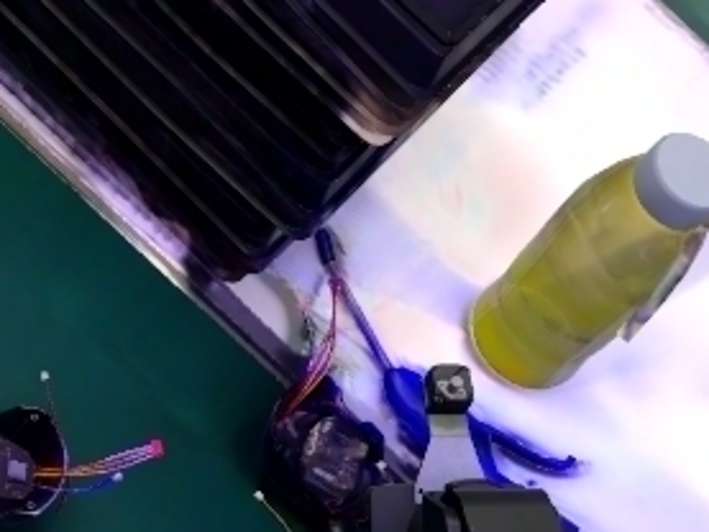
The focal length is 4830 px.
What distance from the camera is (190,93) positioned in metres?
3.082

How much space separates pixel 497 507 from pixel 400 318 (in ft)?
1.255

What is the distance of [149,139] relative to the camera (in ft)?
10.269

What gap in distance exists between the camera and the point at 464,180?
3.324 m

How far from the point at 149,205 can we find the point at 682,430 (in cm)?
40.6

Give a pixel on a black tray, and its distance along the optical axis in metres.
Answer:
(270,152), 3.081 metres

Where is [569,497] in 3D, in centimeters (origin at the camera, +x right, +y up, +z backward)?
(14.3, -15.5, -323.1)

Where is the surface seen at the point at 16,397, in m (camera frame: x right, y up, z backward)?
(-0.216, -0.084, -3.082)

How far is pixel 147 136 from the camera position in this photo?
10.269 feet

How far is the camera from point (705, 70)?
3475 millimetres

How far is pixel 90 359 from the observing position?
3123 mm

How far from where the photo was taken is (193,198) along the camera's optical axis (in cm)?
313.1

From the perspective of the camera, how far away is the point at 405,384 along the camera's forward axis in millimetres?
3188
